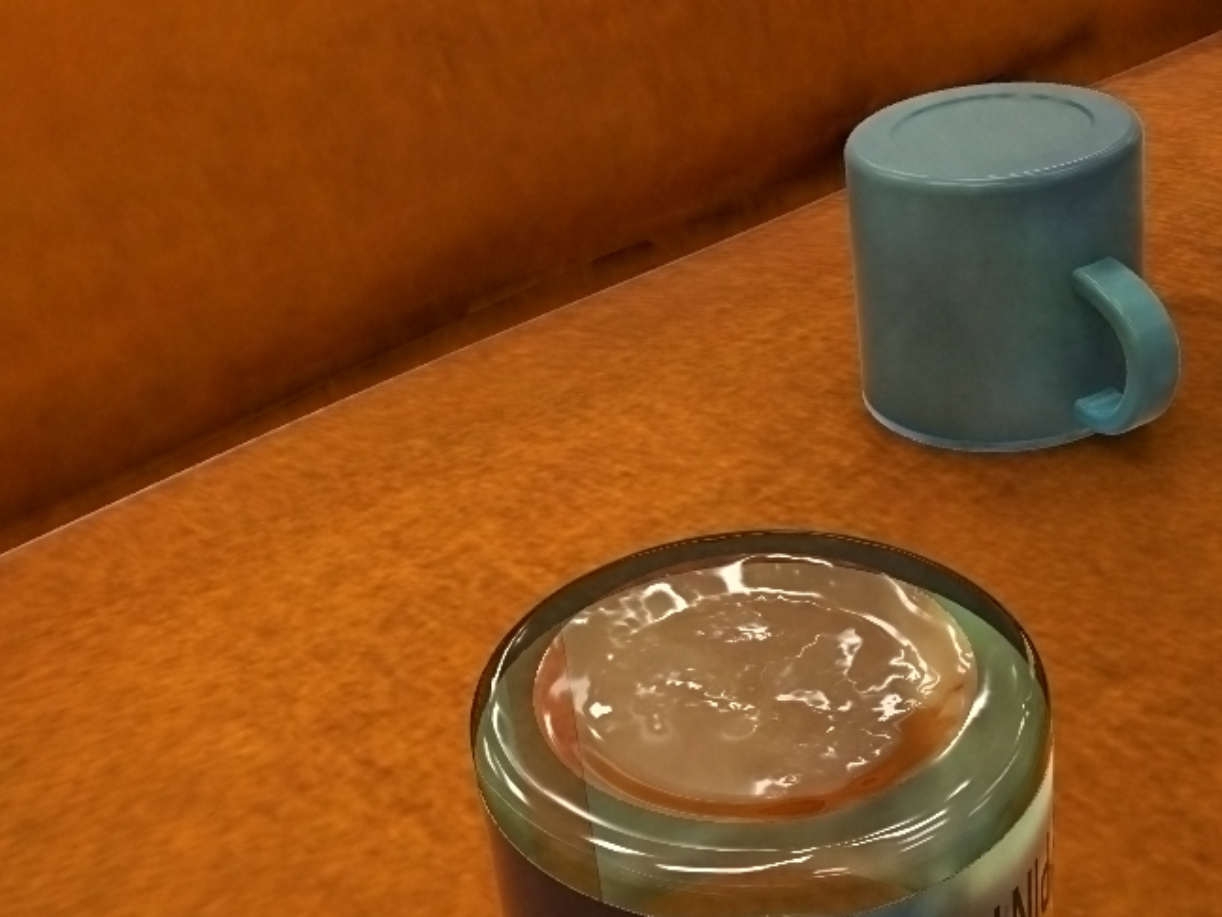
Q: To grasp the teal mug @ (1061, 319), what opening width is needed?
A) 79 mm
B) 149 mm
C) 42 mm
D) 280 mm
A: A) 79 mm
